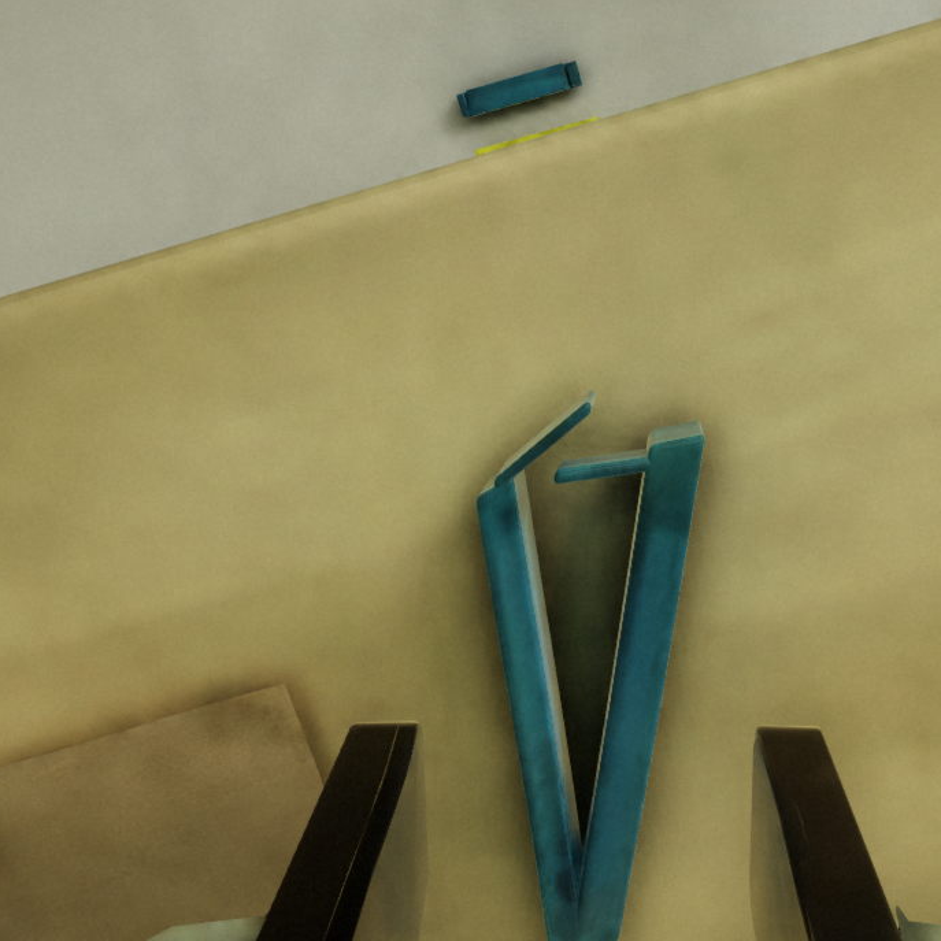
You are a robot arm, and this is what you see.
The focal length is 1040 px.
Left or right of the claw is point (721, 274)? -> right
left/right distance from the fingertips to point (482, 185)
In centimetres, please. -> 1.3 centimetres to the left
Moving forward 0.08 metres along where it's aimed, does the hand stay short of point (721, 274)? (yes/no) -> no
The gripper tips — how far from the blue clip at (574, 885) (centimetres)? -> about 3.1 centimetres
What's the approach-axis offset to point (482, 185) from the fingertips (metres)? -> about 0.033 metres
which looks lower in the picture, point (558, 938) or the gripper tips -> point (558, 938)
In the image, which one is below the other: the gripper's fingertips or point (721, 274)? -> the gripper's fingertips
